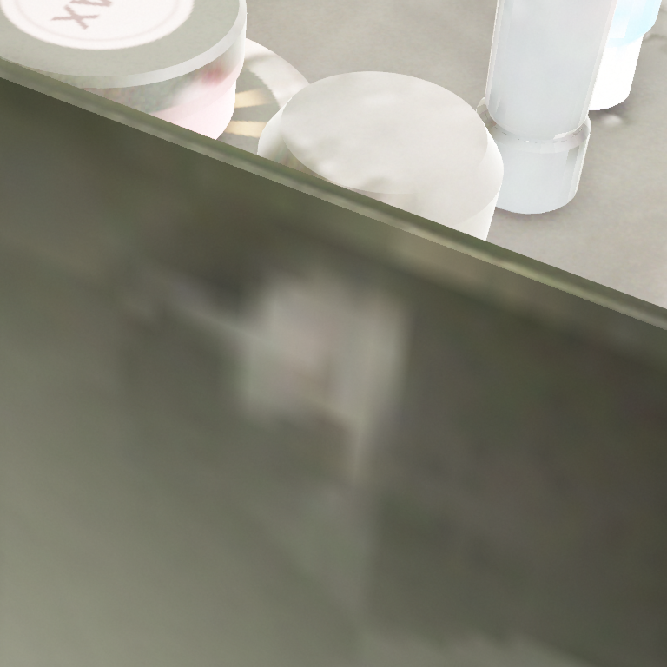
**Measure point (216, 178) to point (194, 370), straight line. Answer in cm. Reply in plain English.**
Measured point to point, point (216, 178) and point (194, 370) are 4.8 cm apart.

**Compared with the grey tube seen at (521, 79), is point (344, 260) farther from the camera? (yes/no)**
no

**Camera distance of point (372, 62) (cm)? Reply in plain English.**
By my estimate, point (372, 62) is 41.7 cm from the camera.

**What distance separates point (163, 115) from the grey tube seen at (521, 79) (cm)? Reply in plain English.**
The straight-line distance between point (163, 115) and the grey tube seen at (521, 79) is 7.8 cm.

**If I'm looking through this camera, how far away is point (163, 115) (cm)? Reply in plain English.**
In camera coordinates, point (163, 115) has a depth of 33.1 cm.

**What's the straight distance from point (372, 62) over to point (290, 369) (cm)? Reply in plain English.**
Point (290, 369) lies at a distance from point (372, 62) of about 13.1 cm.

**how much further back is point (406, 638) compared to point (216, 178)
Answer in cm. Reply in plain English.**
The additional distance from the camera to point (406, 638), beyond point (216, 178), is 5.2 cm.

